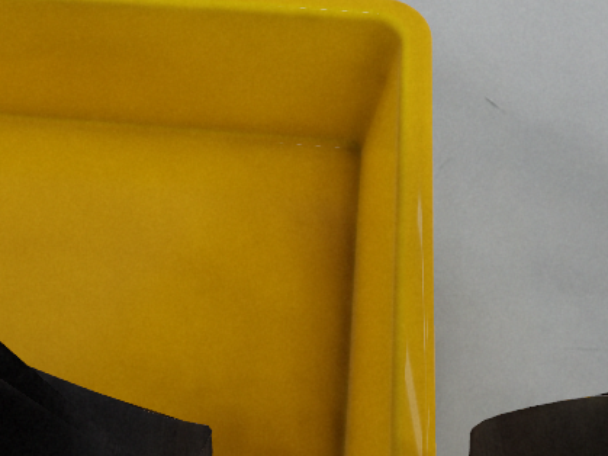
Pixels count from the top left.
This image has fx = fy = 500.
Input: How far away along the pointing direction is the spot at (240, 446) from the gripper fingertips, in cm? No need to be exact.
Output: 7
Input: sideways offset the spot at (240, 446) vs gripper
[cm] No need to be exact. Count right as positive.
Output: -3
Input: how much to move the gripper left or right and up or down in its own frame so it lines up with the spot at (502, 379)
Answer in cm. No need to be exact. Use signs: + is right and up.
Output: (6, -5)
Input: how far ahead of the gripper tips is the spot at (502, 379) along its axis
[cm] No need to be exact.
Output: 9
